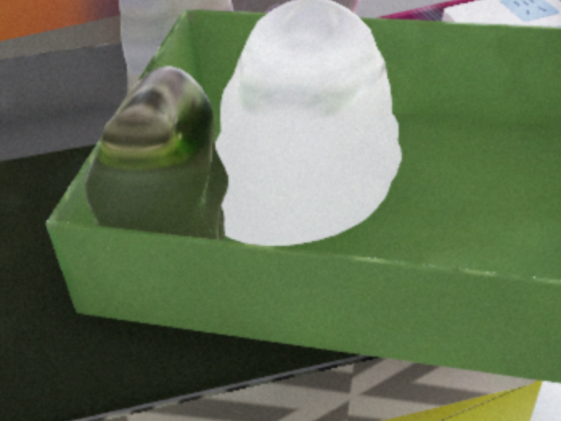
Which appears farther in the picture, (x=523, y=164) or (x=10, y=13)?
(x=10, y=13)

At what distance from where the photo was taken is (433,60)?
429mm

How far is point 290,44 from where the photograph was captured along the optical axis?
0.358 m

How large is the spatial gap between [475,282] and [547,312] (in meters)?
0.024

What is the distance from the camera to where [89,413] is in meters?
0.352

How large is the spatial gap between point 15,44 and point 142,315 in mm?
201

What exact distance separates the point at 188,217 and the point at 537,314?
0.400 ft

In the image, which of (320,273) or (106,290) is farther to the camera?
(106,290)

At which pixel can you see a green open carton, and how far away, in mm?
[481, 224], 392 mm

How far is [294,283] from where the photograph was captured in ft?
1.109

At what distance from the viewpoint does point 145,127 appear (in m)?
0.326

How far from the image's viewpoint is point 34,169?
17.54 inches

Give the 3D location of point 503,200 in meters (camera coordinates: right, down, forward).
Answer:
(0.088, -0.004, 0.401)

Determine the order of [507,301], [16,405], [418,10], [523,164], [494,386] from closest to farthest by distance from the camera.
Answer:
1. [507,301]
2. [16,405]
3. [494,386]
4. [523,164]
5. [418,10]

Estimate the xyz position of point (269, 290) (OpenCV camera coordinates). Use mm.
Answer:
(-4, 27, 344)

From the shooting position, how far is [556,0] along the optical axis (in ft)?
2.480

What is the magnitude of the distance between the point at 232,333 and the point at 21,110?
0.654 ft

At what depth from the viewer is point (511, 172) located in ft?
1.356
